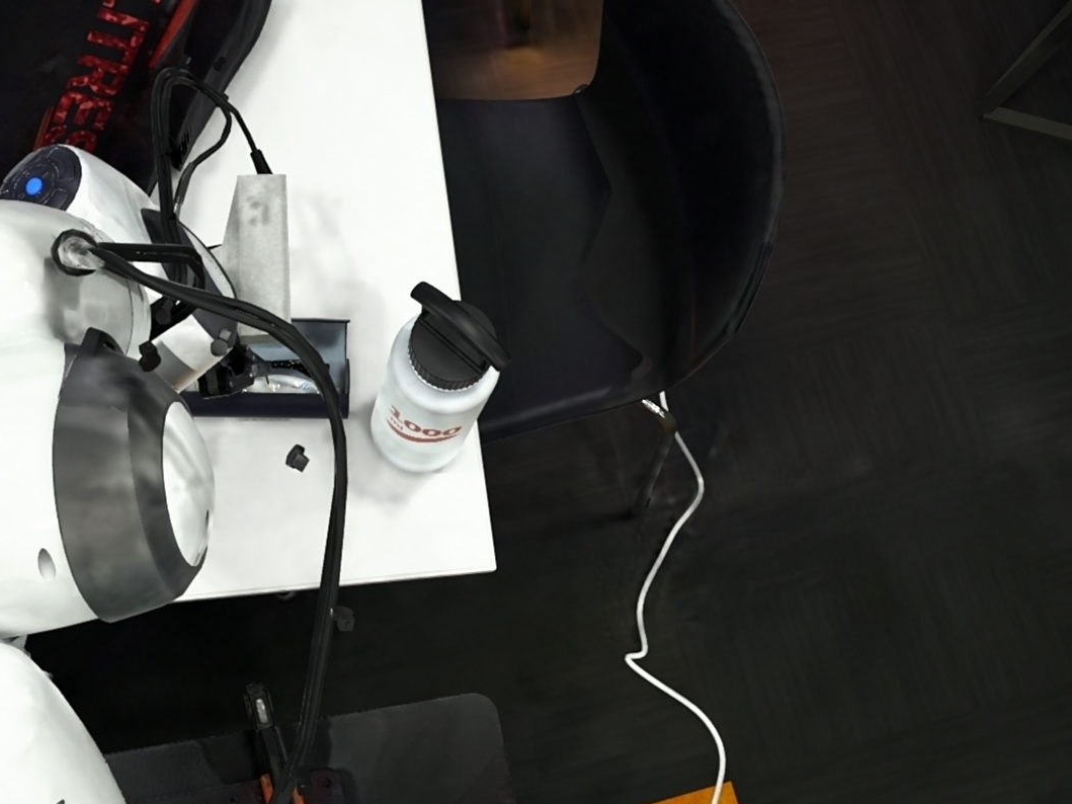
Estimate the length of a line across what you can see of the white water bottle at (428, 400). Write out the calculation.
True size ≈ 9.2 cm
Opposite edges: (383, 375), (473, 425)
Size in pixels = sqrt((473 - 383)^2 + (425 - 375)^2) = 103 px
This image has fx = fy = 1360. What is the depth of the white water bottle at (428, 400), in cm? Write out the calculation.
Distance from the camera = focal length * true size / size in pixels = 1360 * 9.2 / 103 = 121.5 cm
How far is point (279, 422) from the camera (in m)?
1.281
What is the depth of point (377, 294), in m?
1.326
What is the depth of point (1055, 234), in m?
2.304
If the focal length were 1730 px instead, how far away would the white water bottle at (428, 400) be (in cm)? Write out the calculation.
Distance from the camera = focal length * true size / size in pixels = 1730 * 9.2 / 103 = 154.5 cm
